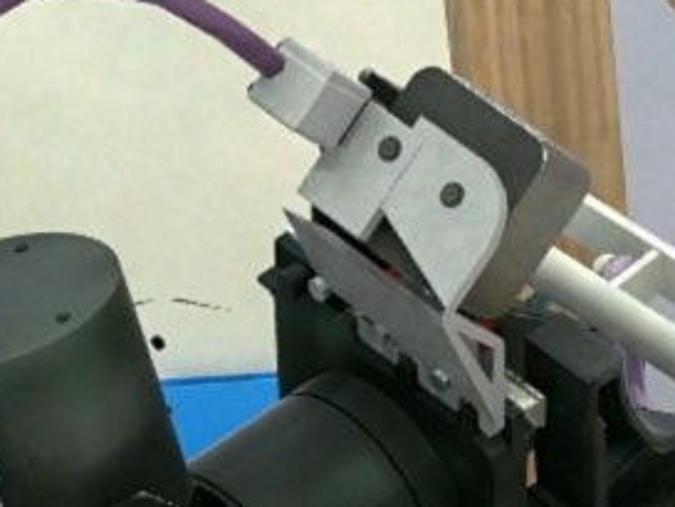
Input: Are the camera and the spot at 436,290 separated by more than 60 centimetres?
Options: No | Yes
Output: Yes
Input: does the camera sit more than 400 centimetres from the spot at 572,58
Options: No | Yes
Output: No
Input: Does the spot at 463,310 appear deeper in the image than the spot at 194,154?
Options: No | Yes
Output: No
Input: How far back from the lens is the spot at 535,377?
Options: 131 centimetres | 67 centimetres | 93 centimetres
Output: 131 centimetres
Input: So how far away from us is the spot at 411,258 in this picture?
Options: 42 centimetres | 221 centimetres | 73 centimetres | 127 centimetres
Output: 127 centimetres
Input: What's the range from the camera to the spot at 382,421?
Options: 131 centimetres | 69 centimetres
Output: 131 centimetres
